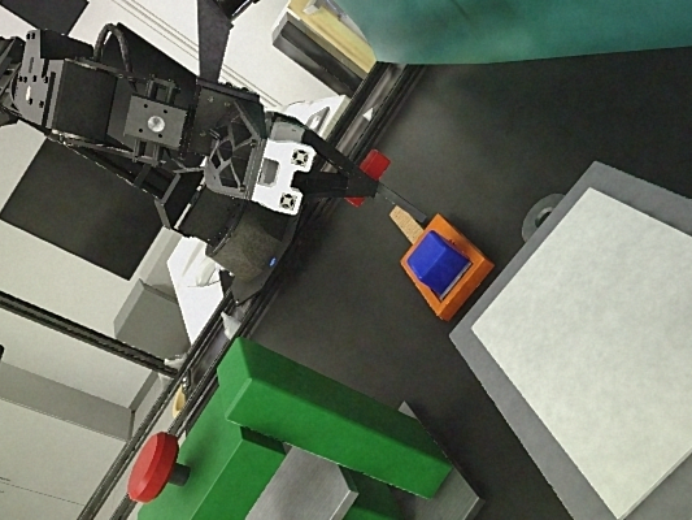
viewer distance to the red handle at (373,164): 0.42 m
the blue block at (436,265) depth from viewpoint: 0.45 m
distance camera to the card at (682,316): 0.20 m
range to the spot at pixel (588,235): 0.26 m
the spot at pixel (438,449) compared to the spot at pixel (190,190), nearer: the spot at pixel (438,449)
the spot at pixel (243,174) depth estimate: 0.36 m
